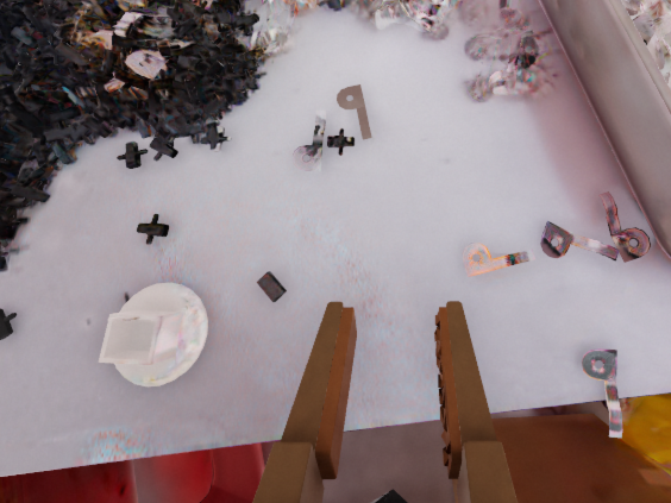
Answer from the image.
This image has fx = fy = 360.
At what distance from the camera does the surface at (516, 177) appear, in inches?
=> Maybe 4.9 in.
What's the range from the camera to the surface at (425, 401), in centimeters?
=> It's roughly 12.9 cm from the lens.
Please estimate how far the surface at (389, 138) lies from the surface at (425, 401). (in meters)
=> About 0.095 m, straight-line.
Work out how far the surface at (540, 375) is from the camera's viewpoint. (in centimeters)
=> 12.1 cm.
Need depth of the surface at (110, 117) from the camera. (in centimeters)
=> Roughly 15.2 cm.
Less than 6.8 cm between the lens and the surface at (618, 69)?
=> No
